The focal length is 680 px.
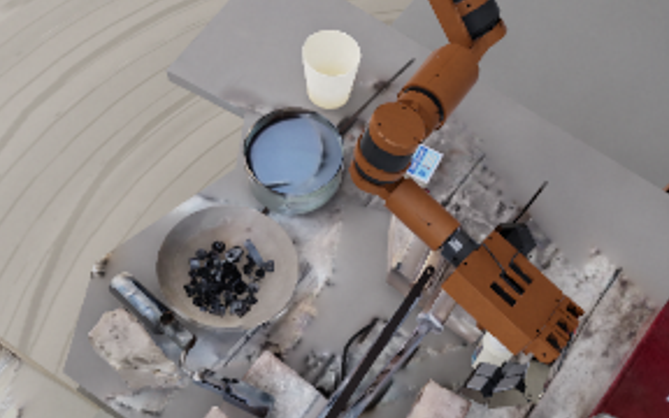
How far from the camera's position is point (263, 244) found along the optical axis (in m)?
1.096

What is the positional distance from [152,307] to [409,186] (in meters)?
0.415

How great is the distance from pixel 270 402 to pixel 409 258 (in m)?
0.302

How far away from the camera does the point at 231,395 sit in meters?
0.907

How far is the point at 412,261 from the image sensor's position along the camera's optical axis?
103.2 cm

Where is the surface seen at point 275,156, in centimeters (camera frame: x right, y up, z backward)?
(-9.5, 8.2, -112.9)

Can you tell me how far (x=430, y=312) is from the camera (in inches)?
37.77

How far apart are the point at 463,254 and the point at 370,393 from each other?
0.807 ft

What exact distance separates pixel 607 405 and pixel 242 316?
1.909ft

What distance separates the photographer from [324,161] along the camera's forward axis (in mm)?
1130

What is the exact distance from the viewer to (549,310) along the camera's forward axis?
2.675 ft

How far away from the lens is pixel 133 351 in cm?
90.7

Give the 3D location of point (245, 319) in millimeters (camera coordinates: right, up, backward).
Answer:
(-134, -169, -1033)

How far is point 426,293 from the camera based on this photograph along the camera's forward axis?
989mm
